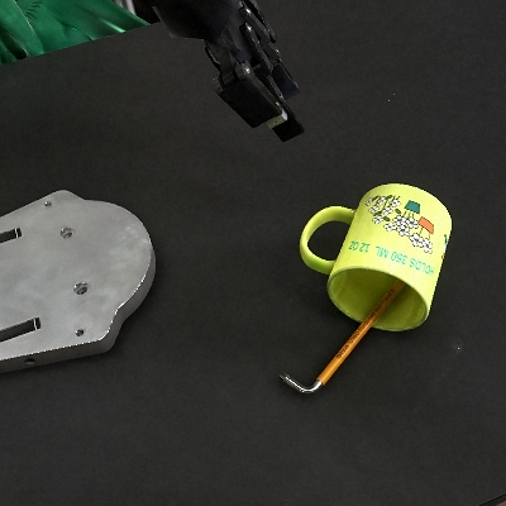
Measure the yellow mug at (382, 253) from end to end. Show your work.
Actual size ≈ 12.0 cm
Edges: (302, 232), (440, 269)
Apparent size = √((440 − 302)² + (269 − 232)²) = 143 px
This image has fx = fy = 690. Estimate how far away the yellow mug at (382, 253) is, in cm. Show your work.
Distance = focal length × actual size ÷ apparent size = 690 × 12.0 ÷ 143 = 57.9 cm
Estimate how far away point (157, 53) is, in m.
0.859
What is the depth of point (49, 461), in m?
0.544
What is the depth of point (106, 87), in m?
0.824
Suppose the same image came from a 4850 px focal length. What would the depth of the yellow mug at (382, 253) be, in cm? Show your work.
Distance = focal length × actual size ÷ apparent size = 4850 × 12.0 ÷ 143 = 407.0 cm
